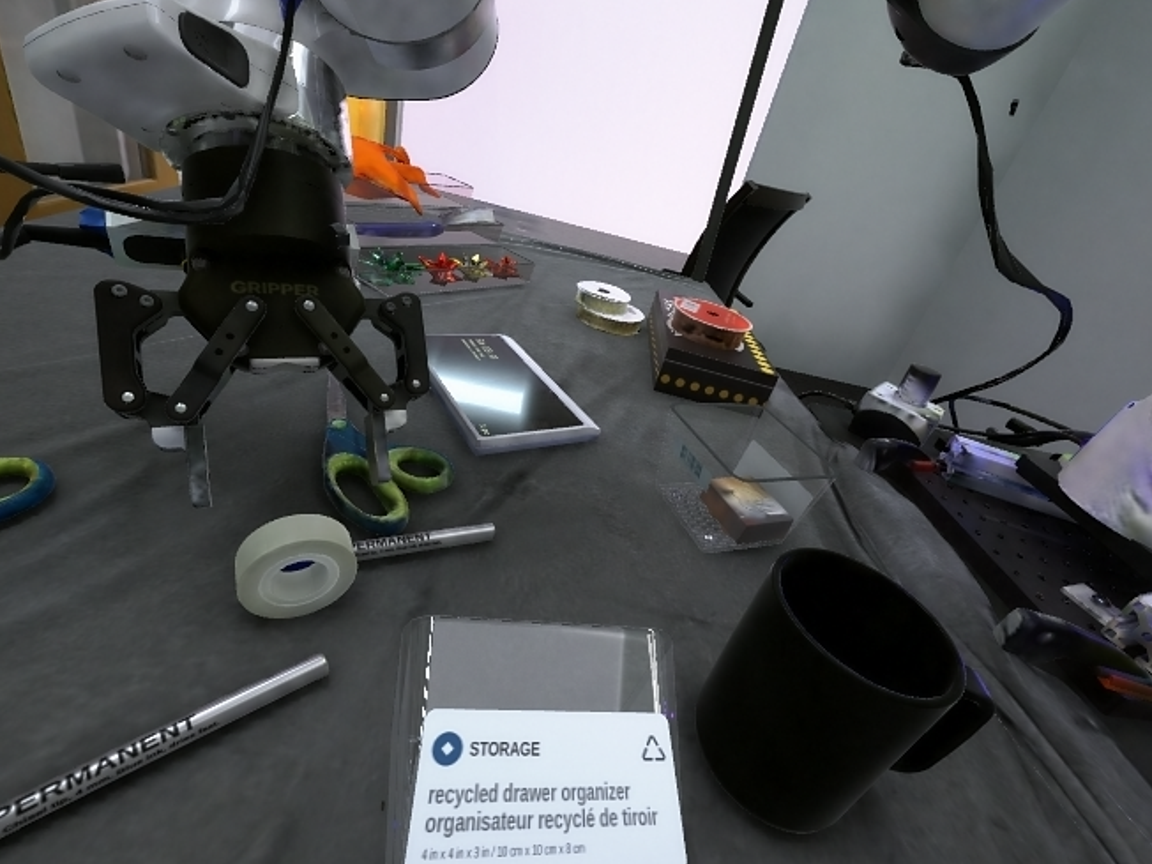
1. What's the z-distance of the clear box near (564, 780) from the camera in inches? A rough figure will do. Number only.
6
2. length the black mug near (803, 656) please
[inches] A rough figure will do. Number only.
5
3. Say how far the tape roll near (322, 582) is from the clear box near (564, 780). [inches] A rough figure will do. Number only.
7
